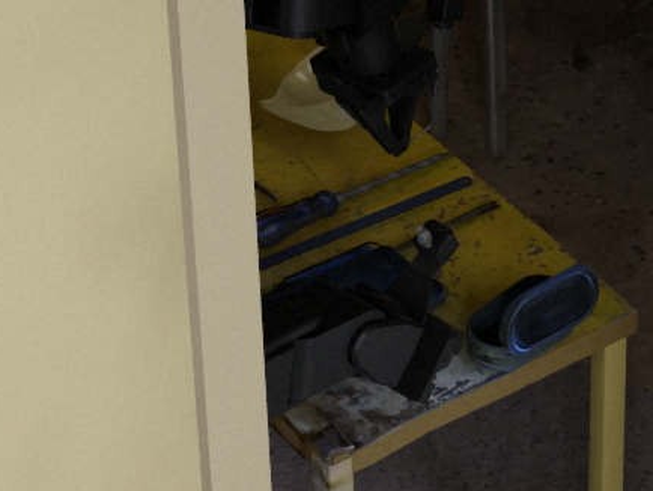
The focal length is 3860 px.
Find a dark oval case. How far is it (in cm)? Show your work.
Location: (513, 338)
Opposite edges: (471, 356), (595, 273)
Span in the image = √((595 − 471)² + (356 − 273)²) = 149 px
Physical span ≈ 12.9 cm
Depth = focal length × physical span / span in the image = 3860 × 12.9 / 149 = 334.2 cm
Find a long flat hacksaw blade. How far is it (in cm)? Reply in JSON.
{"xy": [444, 192], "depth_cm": 351.4}
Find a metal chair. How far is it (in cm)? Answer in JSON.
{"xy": [489, 36], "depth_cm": 423.5}
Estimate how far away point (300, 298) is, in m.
3.042
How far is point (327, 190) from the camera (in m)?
3.489
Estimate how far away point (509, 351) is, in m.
3.308
